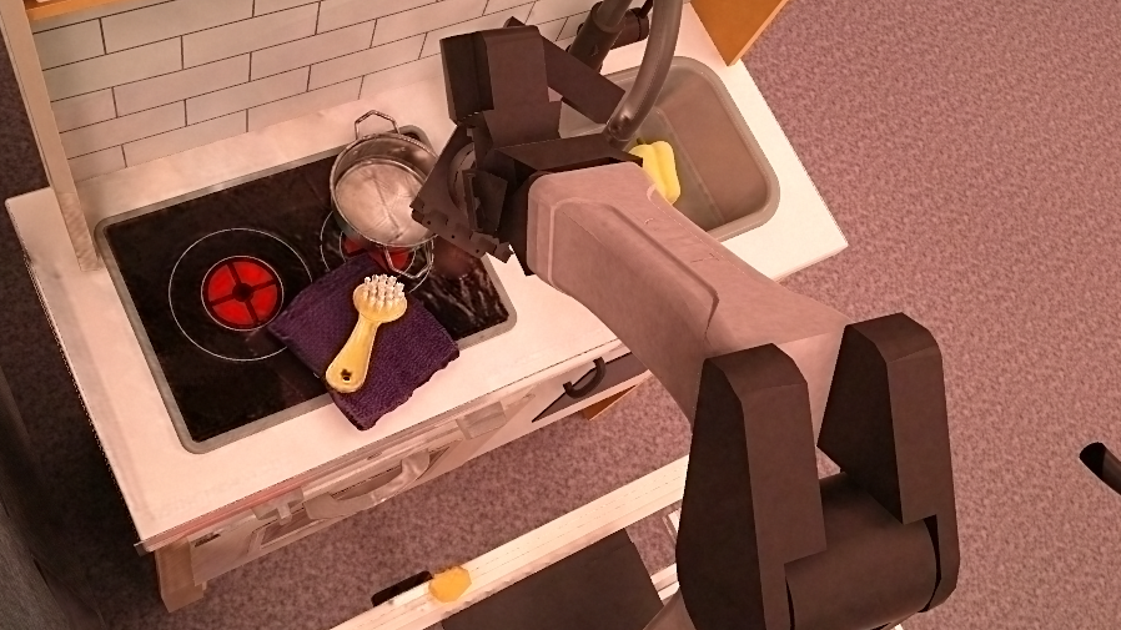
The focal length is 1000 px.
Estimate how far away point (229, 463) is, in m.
0.725
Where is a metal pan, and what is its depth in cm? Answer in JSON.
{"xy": [377, 200], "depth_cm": 81.0}
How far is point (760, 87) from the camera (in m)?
1.791
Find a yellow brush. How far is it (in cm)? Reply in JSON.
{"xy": [376, 310], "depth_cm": 75.2}
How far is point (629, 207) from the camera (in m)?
0.476
